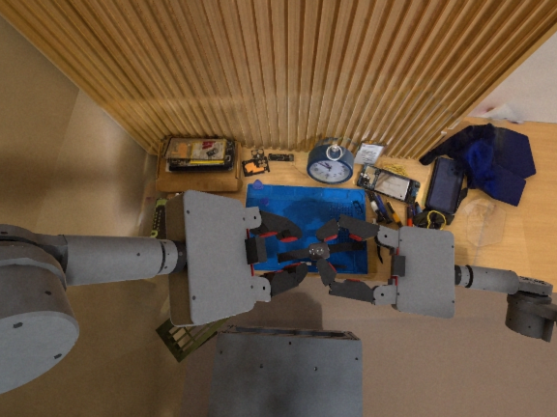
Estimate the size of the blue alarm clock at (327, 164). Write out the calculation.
True span ≈ 11.1 cm
Endpoints: (307, 164), (353, 164)
Span in pixels = 353 − 307 = 46 px
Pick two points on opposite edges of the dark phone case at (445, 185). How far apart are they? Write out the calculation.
True span ≈ 8.8 cm
Endpoints: (430, 182), (461, 189)
Span in pixels = √((461 − 430)² + (189 − 182)²) = 32 px
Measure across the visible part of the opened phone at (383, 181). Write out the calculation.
True span ≈ 16.5 cm
Endpoints: (359, 173), (417, 193)
Span in pixels = √((417 − 359)² + (193 − 173)²) = 61 px
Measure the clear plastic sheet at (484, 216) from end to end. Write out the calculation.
True span ≈ 12.5 cm
Endpoints: (483, 199), (488, 244)
Span in pixels = √((488 − 483)² + (244 − 199)²) = 45 px
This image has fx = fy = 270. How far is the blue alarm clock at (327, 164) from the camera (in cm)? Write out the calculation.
Distance = focal length × true span / span in pixels = 270 × 11.1 / 46 = 65.2 cm
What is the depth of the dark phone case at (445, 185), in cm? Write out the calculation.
Distance = focal length × true span / span in pixels = 270 × 8.8 / 32 = 74.2 cm
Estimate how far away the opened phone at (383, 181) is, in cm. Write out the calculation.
Distance = focal length × true span / span in pixels = 270 × 16.5 / 61 = 73.0 cm
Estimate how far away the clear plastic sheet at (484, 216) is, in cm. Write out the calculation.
Distance = focal length × true span / span in pixels = 270 × 12.5 / 45 = 75.0 cm
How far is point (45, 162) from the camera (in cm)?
49.0
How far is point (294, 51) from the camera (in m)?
0.435
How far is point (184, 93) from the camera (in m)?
0.560
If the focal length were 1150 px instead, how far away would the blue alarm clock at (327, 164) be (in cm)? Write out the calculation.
Distance = focal length × true span / span in pixels = 1150 × 11.1 / 46 = 277.5 cm
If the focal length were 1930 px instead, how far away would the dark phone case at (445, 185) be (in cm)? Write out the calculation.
Distance = focal length × true span / span in pixels = 1930 × 8.8 / 32 = 530.8 cm
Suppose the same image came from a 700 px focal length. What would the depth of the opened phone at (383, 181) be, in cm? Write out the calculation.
Distance = focal length × true span / span in pixels = 700 × 16.5 / 61 = 189.3 cm
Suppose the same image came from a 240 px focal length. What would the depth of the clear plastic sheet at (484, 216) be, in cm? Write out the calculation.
Distance = focal length × true span / span in pixels = 240 × 12.5 / 45 = 66.7 cm
